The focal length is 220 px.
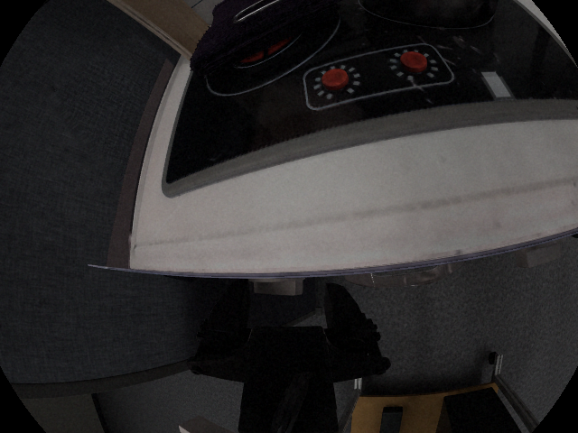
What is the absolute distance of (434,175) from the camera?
2.59 inches

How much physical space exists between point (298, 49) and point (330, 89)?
45 millimetres

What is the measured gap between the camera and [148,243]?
0.444 ft

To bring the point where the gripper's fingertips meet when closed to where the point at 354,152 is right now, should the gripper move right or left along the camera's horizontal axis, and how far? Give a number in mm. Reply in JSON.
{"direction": "right", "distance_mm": 26}

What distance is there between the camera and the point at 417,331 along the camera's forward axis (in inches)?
21.29

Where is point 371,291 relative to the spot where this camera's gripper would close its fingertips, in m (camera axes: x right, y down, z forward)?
(0.257, 0.180, 0.488)

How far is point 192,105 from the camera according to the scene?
0.457 ft

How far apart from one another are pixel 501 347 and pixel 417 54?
0.839 m

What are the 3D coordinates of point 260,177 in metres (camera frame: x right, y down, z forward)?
(-0.013, -0.018, 0.100)

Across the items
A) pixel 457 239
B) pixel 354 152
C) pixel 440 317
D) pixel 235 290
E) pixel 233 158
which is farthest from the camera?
pixel 440 317

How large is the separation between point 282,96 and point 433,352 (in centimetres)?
76.4

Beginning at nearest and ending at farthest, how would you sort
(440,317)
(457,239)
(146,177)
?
(457,239)
(146,177)
(440,317)

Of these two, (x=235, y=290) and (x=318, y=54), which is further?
(x=235, y=290)

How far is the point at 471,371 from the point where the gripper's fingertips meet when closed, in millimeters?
766

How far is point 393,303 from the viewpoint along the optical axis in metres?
0.598

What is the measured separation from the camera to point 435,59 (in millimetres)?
67

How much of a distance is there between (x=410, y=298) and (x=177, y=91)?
0.722 meters

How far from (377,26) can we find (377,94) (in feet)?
0.178

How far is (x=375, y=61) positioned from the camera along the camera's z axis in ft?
0.263

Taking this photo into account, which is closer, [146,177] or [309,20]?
[309,20]

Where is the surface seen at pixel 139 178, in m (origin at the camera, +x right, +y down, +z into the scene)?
(-0.132, -0.034, 0.165)

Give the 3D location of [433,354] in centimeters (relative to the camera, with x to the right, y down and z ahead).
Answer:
(44.5, 42.6, 49.5)

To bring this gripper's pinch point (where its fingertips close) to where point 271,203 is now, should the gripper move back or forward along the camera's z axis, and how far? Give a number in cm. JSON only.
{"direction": "back", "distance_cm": 5.6}

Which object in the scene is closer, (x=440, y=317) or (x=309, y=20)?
(x=309, y=20)

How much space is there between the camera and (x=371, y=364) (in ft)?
0.281

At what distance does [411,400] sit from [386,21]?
0.778 metres

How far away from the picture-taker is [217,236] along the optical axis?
104mm
